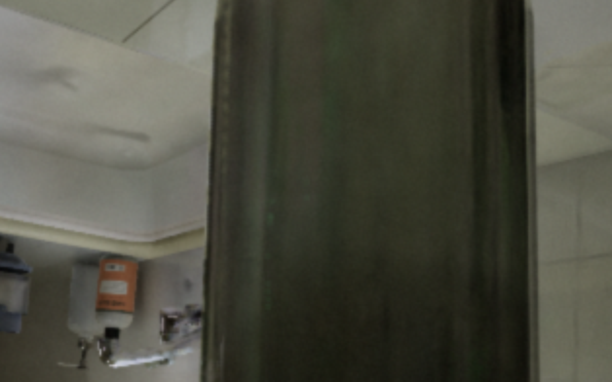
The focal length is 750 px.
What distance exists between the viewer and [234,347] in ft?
0.449

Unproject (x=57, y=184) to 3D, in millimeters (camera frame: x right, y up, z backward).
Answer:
(-404, 12, -1191)

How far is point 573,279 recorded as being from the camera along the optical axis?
66.9cm

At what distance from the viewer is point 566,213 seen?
0.692 metres

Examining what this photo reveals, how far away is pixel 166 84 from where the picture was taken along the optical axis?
3.336 feet

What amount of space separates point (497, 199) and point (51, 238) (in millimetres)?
1163

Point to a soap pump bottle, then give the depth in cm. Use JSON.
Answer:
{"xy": [117, 318], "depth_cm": 126.5}

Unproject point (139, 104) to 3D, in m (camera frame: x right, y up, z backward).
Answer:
(-0.242, 0.123, -1.083)

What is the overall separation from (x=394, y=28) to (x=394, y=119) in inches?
0.65

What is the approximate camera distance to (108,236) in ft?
4.131

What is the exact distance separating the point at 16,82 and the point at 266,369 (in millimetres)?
990

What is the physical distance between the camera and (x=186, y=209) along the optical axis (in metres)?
1.172

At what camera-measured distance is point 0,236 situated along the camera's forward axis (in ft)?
3.934

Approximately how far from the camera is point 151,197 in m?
1.246
